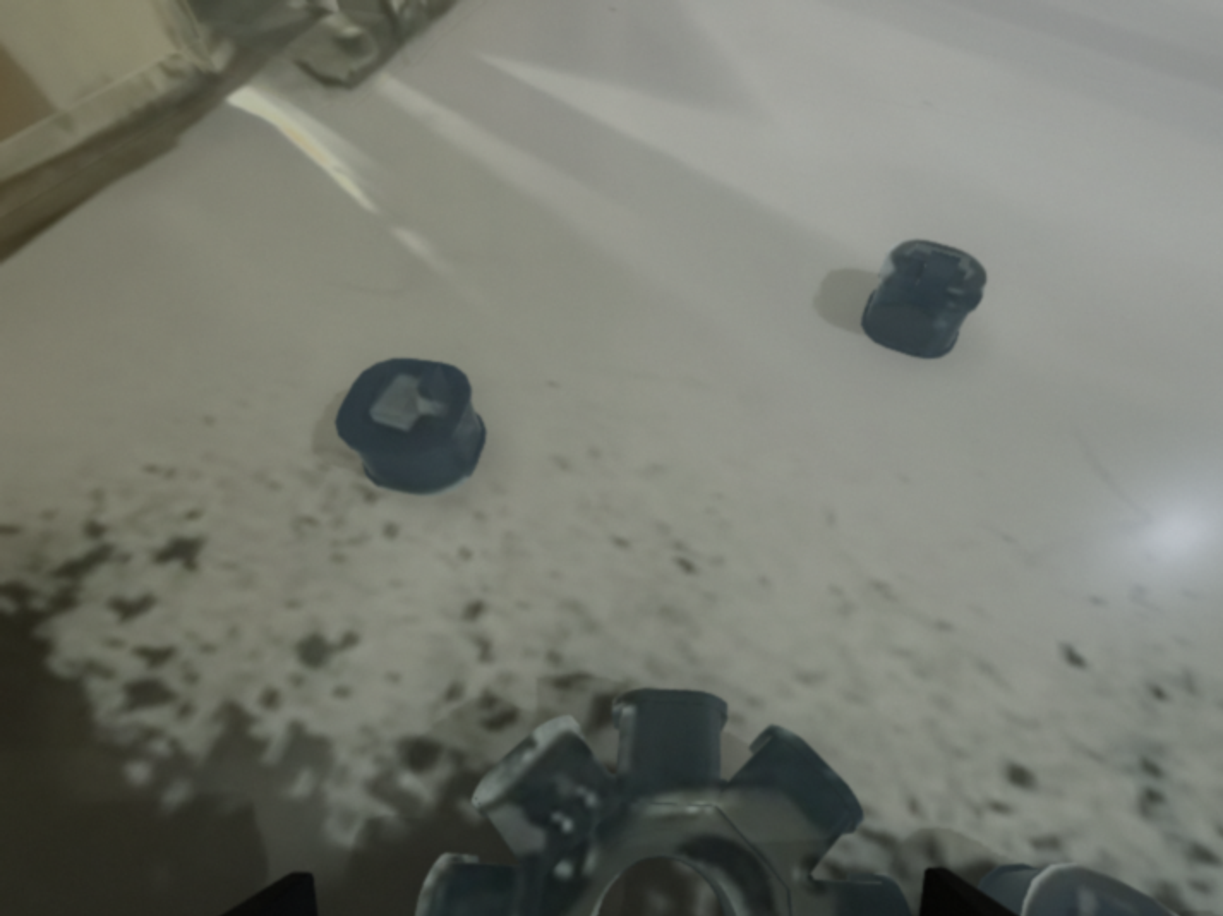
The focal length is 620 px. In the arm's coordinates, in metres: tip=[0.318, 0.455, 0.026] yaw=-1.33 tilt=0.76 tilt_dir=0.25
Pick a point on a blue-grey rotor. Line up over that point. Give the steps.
Blue-grey rotor: pixel (662, 788)
Going straight down, the gripper lands at: (627, 898)
Offset right in the picture ≈ 0.006 m
Offset up in the picture ≈ 0.016 m
Picture right, in the arm's axes = (cos(yaw), sin(yaw)) = (cos(-1.33), sin(-1.33)) = (0.238, -0.971)
Picture up, in the arm's axes = (-sin(yaw), cos(yaw)) = (0.971, 0.238)
Move = offset right × picture right + offset up × picture up = 0.006 × (0.238, -0.971) + 0.016 × (0.971, 0.238) = (0.017, -0.002) m
Target = tip + move = (0.318, 0.455) + (0.017, -0.002) = (0.335, 0.453) m
Distance to move = √(0.017² + (-0.002)²) = 0.017 m
Already lined up (within 0.02 m)? 0.017 < 0.02, so yes
